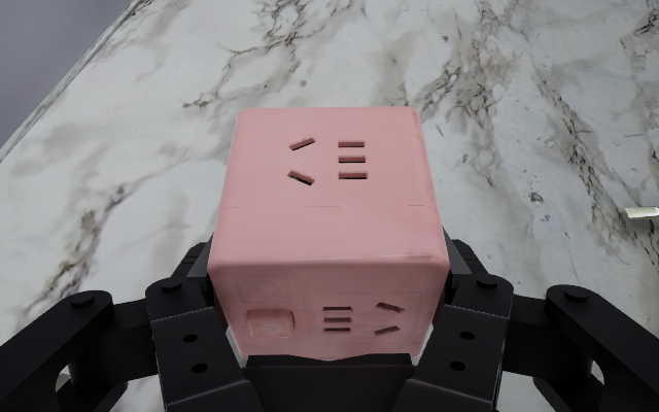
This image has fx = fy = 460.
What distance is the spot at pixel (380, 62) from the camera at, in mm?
301 mm
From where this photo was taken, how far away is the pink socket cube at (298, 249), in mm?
110 mm
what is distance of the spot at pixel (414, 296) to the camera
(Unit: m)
0.120 m
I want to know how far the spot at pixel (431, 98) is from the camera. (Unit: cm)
28.6 cm
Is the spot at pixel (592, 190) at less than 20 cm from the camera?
no
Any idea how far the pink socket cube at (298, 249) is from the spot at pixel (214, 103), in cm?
19.4 cm
